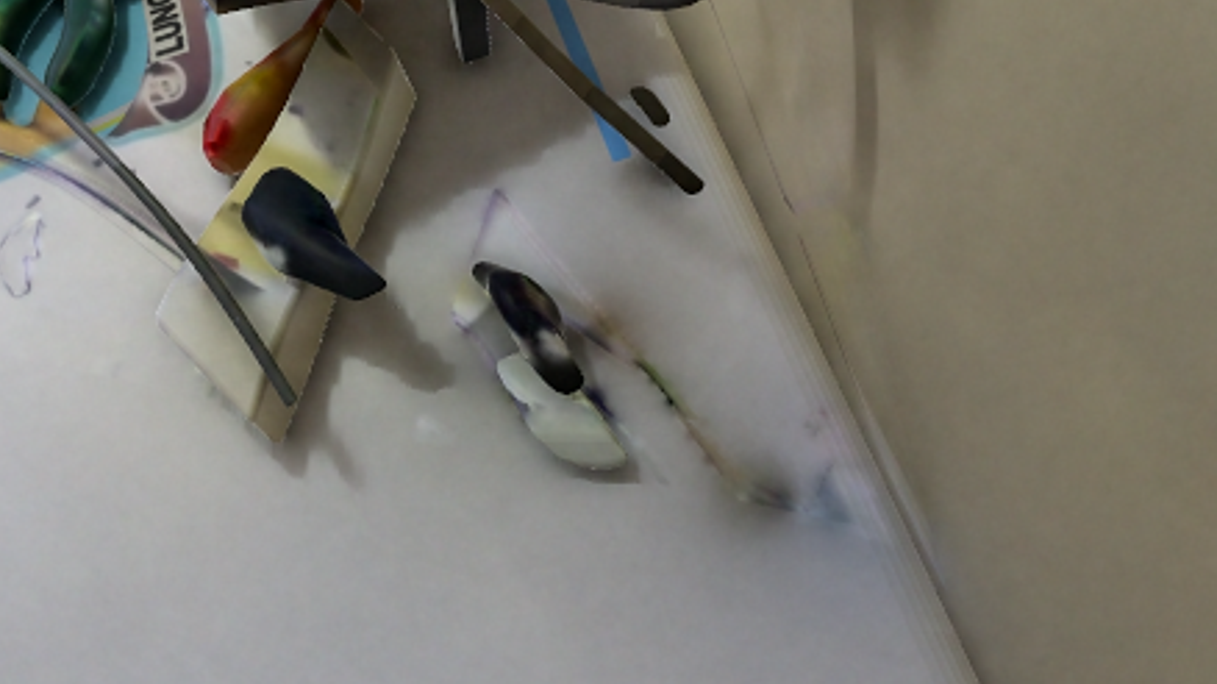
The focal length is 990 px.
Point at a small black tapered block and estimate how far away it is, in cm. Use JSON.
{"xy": [284, 229], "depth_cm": 38.3}
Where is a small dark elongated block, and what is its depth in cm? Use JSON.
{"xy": [545, 340], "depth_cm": 37.1}
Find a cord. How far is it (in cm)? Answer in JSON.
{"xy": [254, 343], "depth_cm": 36.8}
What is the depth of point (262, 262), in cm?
39.6
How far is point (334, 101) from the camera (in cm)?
42.4
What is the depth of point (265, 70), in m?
0.435
